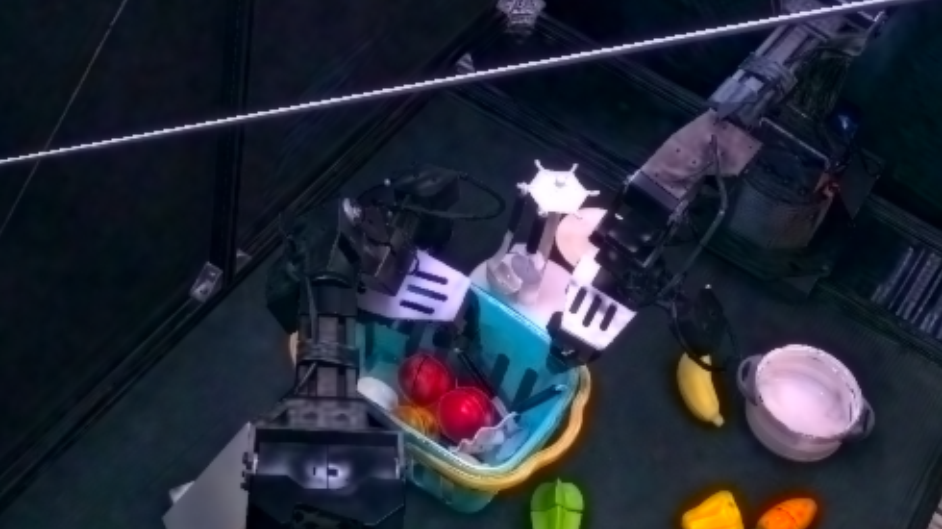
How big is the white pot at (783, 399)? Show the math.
Physical size: about 12.4 cm
Opposite edges: (777, 348), (829, 455)
Size in the image = sqrt((829 - 777)^2 + (455 - 348)^2) = 119 px
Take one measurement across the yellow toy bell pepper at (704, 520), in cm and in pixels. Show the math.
Physical size: about 5.4 cm
Opposite edges: (684, 526), (737, 511)
Size in the image = sqrt((737 - 684)^2 + (526 - 511)^2) = 55 px
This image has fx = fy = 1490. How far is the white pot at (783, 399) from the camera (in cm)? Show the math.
Distance = focal length * physical size / size in the image = 1490 * 12.4 / 119 = 155.3 cm
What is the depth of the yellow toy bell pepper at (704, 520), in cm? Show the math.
Distance = focal length * physical size / size in the image = 1490 * 5.4 / 55 = 146.3 cm
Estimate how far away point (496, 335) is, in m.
1.474
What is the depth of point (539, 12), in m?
1.950
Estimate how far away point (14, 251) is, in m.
1.186
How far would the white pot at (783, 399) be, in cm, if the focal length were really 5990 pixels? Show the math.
Distance = focal length * physical size / size in the image = 5990 * 12.4 / 119 = 624.2 cm
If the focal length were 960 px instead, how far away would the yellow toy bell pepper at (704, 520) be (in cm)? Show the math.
Distance = focal length * physical size / size in the image = 960 * 5.4 / 55 = 94.3 cm
